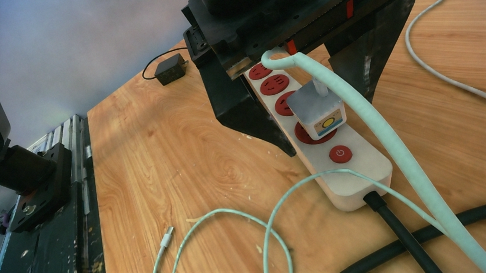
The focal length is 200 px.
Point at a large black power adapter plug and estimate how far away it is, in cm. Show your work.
Location: (165, 75)
Opposite edges: (155, 77), (188, 61)
Apparent size = √((188 − 155)² + (77 − 61)²) = 37 px
True size ≈ 8.2 cm
Depth = focal length × true size / apparent size = 200 × 8.2 / 37 = 44.3 cm
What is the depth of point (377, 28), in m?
0.10
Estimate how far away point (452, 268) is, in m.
0.12
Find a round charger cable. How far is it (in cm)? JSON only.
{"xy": [412, 52], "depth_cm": 22.8}
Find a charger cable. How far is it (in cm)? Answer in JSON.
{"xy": [336, 84], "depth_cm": 4.3}
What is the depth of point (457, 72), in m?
0.20
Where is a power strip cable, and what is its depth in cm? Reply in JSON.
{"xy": [397, 248], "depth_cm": 12.7}
